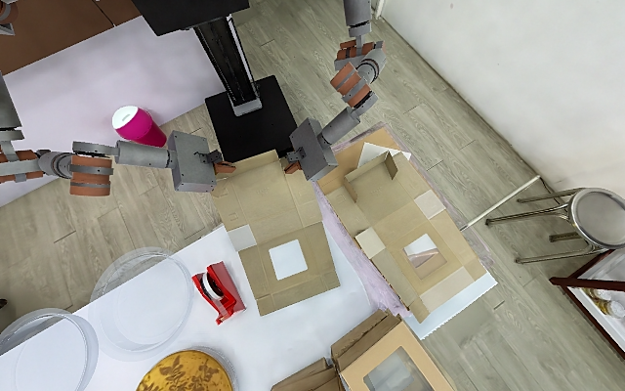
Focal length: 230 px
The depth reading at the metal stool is 109.6 centimeters.
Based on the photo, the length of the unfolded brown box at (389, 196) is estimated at 46.4 centimeters.
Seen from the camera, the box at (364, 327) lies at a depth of 57.1 centimeters.
